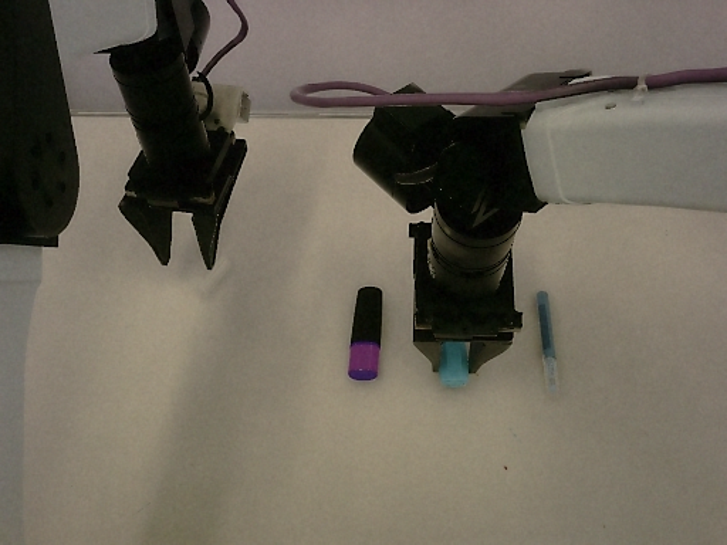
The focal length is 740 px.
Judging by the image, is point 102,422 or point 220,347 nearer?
point 102,422

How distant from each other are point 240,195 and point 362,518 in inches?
16.56

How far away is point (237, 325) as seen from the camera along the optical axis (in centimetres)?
70.6

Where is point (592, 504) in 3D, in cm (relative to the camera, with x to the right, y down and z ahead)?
(17.3, 17.5, 56.2)

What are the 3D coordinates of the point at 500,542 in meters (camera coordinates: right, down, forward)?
(0.100, 0.197, 0.544)

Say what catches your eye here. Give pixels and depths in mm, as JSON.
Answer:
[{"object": "blue pen", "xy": [544, 303], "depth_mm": 695}, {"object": "purple pen cap", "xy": [358, 366], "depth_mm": 644}, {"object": "black highlighter", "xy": [362, 322], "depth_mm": 681}]

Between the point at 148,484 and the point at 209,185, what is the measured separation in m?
0.251

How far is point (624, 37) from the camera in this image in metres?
0.889

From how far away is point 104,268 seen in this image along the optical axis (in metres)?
0.770

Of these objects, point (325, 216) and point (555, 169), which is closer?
point (555, 169)

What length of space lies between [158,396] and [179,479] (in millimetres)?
87

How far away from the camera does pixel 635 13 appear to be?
2.846ft

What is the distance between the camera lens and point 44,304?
737mm

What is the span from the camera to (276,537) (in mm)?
554

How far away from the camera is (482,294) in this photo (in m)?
0.546

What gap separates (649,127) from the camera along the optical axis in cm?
33.9

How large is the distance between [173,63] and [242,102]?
0.465 feet

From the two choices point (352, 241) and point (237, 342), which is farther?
point (352, 241)
